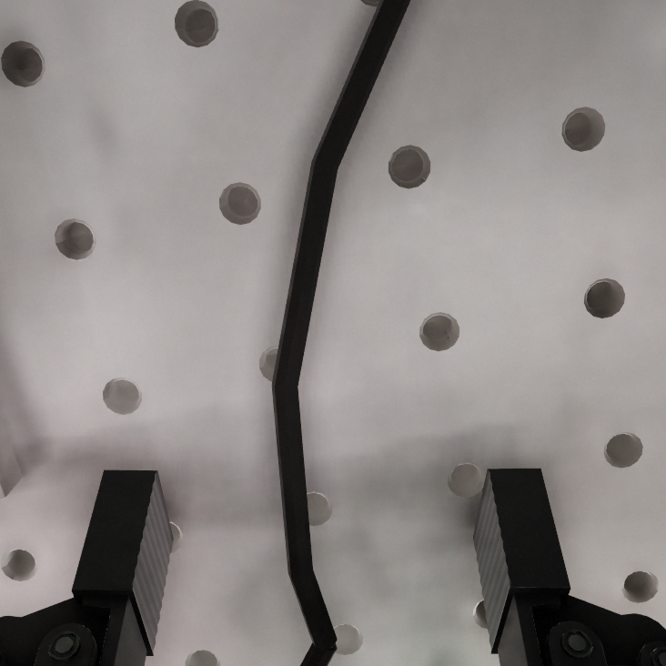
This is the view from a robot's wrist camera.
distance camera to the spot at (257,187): 115 millimetres
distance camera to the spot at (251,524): 130 millimetres
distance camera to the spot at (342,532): 130 millimetres
